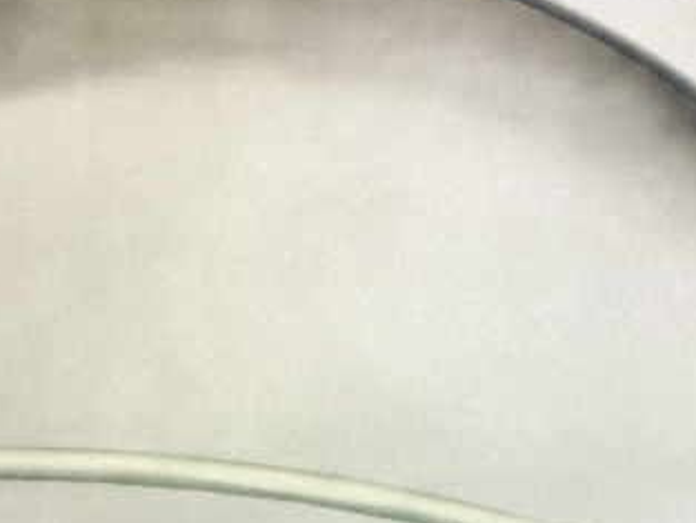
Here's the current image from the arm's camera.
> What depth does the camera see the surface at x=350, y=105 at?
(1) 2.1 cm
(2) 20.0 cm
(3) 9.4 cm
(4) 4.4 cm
3
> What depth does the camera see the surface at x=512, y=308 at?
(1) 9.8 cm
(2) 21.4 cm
1
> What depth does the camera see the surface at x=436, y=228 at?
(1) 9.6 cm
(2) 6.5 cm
1
